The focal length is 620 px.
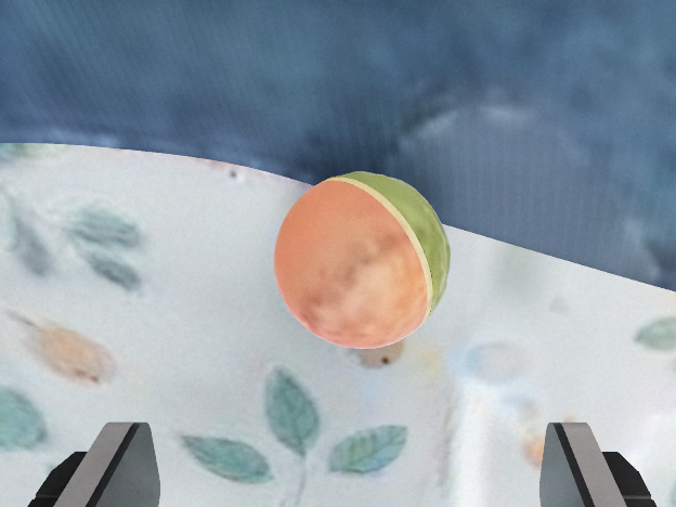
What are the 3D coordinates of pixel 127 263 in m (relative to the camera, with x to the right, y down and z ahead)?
(-0.068, 0.003, 0.206)

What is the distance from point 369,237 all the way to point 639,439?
0.473 feet

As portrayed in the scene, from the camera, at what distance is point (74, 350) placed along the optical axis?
222mm

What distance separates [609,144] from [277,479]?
168 millimetres

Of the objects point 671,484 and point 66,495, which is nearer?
point 66,495

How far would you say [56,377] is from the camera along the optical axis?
0.23 meters

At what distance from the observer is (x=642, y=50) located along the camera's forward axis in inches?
6.62

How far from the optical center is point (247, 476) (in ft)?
0.79

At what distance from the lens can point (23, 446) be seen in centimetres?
24.1

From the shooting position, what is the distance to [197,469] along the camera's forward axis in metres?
0.24

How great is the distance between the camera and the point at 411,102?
0.18m

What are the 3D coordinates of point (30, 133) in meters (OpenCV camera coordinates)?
(-0.091, -0.036, 0.191)

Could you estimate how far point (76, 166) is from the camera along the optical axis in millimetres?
194

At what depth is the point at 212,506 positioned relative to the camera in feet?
0.81

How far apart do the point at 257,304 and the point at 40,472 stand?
113mm

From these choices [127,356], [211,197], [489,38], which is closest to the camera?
[489,38]

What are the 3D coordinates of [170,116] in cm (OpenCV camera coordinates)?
(-4.9, -4.1, 18.6)

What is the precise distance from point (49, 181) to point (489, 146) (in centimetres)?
13.4

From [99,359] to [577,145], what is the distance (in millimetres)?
174

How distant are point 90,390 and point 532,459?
16.2 cm

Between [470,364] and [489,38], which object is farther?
[470,364]

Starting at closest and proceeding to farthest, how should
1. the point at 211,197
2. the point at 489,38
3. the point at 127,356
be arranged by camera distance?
the point at 489,38, the point at 211,197, the point at 127,356
